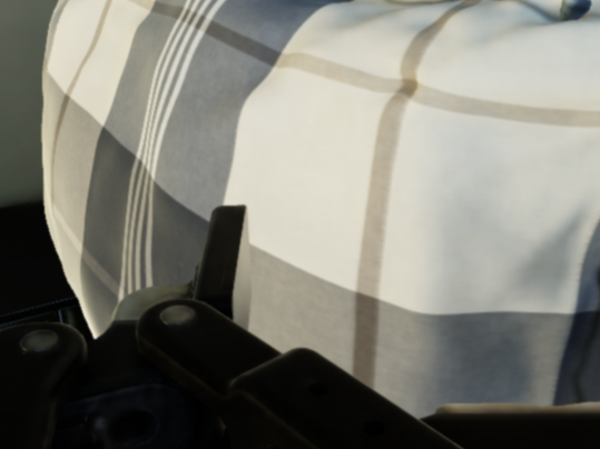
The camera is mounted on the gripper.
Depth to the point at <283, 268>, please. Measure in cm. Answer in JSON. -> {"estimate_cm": 30.8}
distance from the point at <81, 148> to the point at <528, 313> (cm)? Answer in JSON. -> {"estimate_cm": 29.9}
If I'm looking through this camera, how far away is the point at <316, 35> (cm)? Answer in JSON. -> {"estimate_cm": 30.2}
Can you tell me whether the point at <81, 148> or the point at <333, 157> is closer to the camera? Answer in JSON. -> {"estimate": "point at <333, 157>"}
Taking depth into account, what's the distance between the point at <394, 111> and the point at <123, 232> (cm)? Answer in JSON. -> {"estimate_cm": 21.0}
